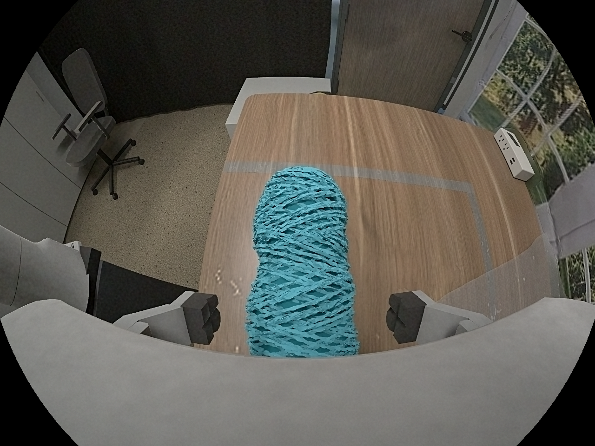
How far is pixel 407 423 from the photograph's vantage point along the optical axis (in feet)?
0.06

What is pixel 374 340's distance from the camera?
23.3 cm

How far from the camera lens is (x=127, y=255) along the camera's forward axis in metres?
1.14

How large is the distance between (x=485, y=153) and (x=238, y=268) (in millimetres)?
585

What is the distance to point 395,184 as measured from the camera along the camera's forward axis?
0.32 meters

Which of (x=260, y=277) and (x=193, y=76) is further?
(x=193, y=76)

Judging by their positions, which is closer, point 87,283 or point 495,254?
point 87,283

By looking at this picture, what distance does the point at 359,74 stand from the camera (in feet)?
4.46

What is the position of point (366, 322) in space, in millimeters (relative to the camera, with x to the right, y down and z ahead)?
(87, 126, 243)

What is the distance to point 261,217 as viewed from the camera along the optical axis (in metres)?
0.21

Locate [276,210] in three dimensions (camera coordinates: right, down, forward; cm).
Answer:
(-2.0, -1.2, 20.5)

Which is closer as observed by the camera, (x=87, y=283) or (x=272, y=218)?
(x=272, y=218)

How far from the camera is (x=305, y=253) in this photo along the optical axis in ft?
0.61

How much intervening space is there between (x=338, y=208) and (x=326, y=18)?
1.48 m

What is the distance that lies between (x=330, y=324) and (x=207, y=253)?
197 mm

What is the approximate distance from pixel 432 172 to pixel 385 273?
21.6 cm

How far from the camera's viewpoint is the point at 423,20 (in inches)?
31.53
